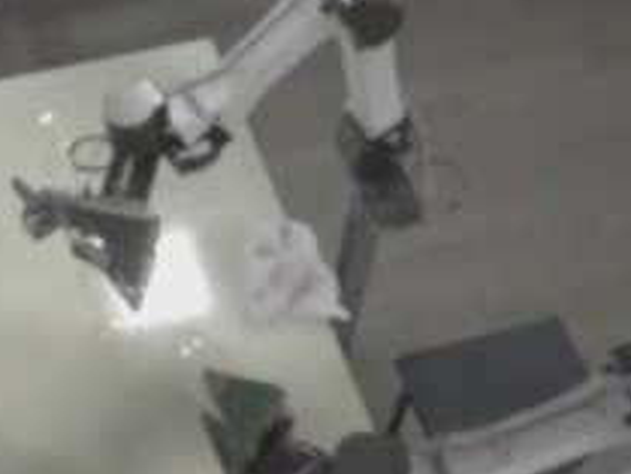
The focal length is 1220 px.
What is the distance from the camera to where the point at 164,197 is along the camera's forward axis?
173.9 centimetres

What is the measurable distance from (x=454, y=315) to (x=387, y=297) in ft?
0.469

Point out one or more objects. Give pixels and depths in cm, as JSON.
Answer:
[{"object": "white cloth", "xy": [276, 261], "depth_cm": 161.3}]

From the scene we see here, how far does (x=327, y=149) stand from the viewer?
2799mm

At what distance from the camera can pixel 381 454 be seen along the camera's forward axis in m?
1.103

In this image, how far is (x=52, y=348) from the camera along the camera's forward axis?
157.3 centimetres

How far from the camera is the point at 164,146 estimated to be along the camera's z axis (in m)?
1.421

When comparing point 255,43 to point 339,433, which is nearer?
point 255,43

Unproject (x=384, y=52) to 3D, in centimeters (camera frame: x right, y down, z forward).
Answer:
(8.3, -22.4, 153.3)

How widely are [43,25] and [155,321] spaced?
1515 millimetres

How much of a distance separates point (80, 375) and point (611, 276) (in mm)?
1466

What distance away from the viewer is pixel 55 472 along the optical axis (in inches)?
57.89

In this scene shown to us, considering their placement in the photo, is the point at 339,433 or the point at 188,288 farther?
the point at 188,288

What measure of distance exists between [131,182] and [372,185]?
502mm

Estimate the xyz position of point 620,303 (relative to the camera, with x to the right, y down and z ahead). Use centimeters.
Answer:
(64.4, 14.4, 263.7)

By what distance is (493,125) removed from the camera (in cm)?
289.6

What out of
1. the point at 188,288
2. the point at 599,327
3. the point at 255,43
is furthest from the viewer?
the point at 599,327

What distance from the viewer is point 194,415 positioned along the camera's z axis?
1.540 meters
